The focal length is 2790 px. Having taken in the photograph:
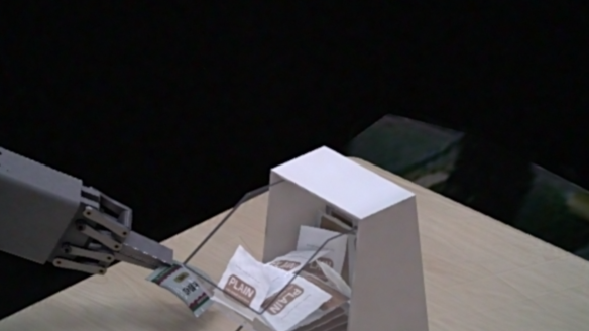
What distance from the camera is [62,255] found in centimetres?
280.6

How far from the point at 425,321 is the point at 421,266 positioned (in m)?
0.056

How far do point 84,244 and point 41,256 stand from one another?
4.4cm

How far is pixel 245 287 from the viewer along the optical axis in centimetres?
248.9

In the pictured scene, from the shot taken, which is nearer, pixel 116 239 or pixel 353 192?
pixel 353 192

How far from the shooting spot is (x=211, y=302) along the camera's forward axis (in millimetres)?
2797

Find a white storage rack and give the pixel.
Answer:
(388, 259)

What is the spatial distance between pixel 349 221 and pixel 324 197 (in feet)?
0.263

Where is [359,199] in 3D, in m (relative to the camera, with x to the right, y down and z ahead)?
(0.057, 0.030, 2.467)

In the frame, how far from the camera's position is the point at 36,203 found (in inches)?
108.18

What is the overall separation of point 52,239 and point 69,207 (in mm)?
47

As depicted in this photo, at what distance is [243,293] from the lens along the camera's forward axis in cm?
248.6

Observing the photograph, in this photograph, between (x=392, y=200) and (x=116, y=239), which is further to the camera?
(x=116, y=239)

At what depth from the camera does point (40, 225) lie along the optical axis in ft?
9.080

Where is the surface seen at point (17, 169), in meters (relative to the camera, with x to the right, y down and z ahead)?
(-0.272, 0.003, 2.742)

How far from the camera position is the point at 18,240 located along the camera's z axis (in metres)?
2.781

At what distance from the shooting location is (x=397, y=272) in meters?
2.482
